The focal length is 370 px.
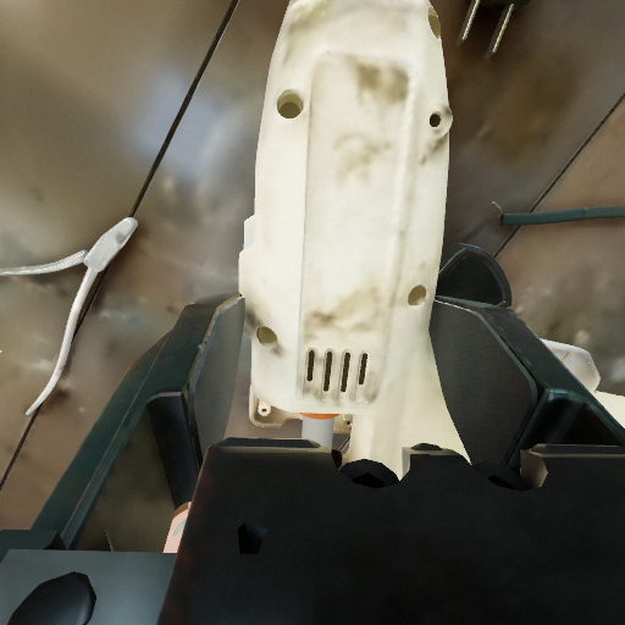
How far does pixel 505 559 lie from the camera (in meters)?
0.021

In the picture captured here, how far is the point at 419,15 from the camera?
76 mm

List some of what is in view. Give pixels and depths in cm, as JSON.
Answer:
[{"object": "blue-grey cord", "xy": [619, 214], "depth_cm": 16.0}]

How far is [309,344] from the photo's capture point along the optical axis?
0.096 metres

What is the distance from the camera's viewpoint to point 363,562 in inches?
0.83

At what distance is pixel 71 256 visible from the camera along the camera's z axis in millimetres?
156

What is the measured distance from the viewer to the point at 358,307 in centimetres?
9.4

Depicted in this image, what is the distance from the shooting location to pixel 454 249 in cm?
14.7

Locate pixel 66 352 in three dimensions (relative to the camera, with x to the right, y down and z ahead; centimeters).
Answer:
(-11.6, 1.9, 17.3)

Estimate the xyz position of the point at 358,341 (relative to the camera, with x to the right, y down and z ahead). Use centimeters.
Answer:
(1.2, 0.8, 9.7)

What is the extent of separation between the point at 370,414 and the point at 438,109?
78 mm

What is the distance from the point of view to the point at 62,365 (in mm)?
175

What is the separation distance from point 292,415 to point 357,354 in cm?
9.0

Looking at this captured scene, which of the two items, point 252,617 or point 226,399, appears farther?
point 226,399

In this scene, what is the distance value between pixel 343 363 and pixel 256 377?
0.027 meters

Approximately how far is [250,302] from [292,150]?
0.042m

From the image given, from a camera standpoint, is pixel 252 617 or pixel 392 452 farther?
pixel 392 452

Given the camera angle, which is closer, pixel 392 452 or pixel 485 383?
pixel 485 383
